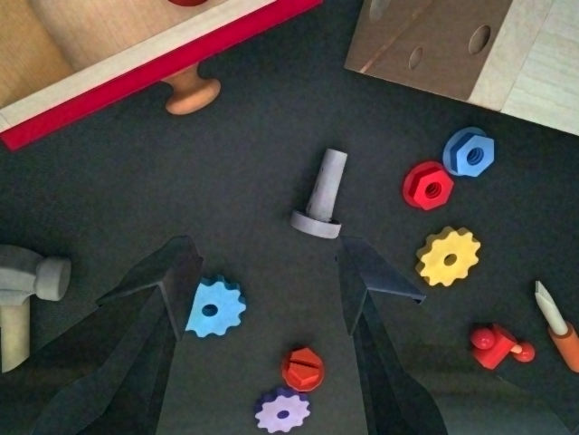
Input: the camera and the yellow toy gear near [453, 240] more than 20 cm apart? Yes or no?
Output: yes
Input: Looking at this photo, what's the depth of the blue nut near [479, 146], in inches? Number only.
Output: 10.2
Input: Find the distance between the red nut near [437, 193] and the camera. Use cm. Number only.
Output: 27.1
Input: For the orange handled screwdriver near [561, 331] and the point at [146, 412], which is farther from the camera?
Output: orange handled screwdriver near [561, 331]
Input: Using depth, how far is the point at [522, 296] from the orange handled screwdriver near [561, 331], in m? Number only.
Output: 0.055
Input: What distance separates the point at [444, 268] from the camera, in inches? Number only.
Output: 12.1
